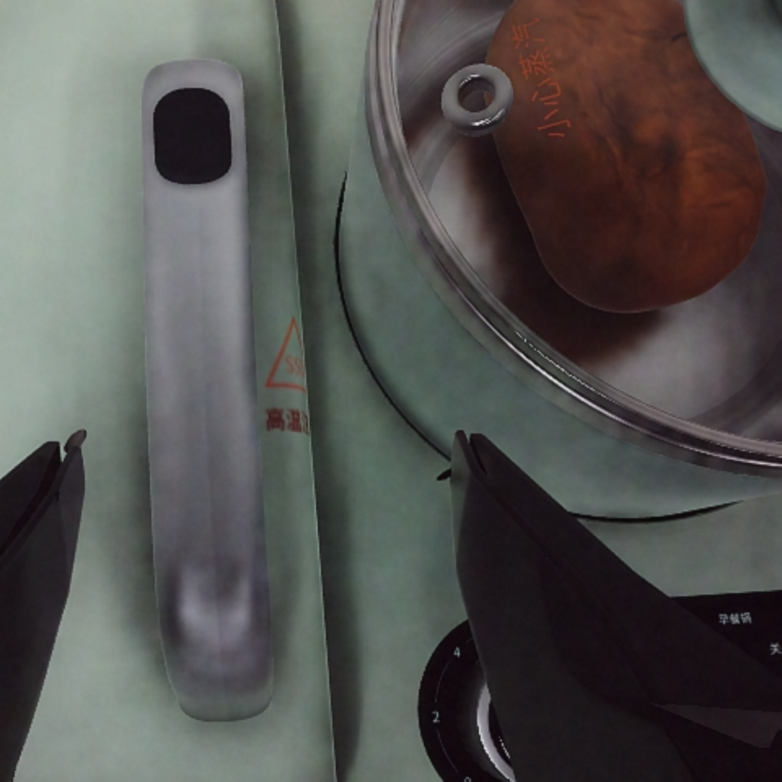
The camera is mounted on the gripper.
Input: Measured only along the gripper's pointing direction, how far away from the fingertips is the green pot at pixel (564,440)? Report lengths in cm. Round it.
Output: approx. 5 cm
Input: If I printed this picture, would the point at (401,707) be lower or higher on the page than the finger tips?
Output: lower
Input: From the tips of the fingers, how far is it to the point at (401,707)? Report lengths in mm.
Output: approx. 128 mm
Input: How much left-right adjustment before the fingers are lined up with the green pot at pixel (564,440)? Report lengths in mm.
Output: 61 mm to the right
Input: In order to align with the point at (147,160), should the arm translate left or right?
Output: left
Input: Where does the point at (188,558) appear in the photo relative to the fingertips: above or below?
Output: below
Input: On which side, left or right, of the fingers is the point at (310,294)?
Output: right
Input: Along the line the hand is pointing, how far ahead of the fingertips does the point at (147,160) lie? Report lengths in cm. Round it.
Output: approx. 9 cm
